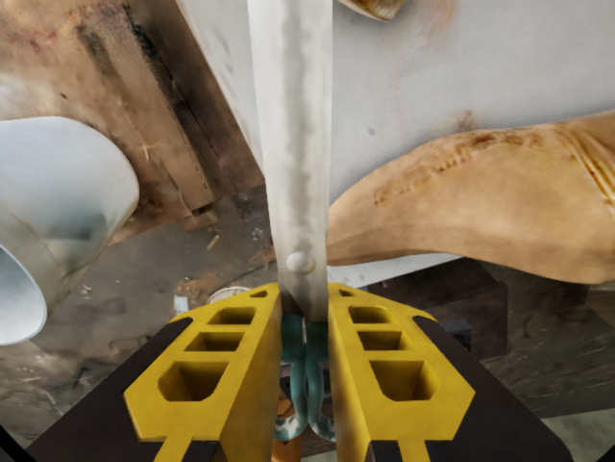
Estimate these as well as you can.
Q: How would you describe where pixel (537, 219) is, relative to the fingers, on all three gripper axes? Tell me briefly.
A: Estimate: 0.117 meters right, 0.009 meters up and 0.043 meters forward.
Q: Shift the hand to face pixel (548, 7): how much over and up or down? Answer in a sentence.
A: Move 0.128 meters right and 0.103 meters up to align with pixel (548, 7).
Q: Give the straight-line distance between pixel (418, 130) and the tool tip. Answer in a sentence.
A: It measures 0.136 meters.
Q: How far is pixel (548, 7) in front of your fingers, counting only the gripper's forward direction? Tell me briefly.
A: Pixel (548, 7): 0.107 meters.
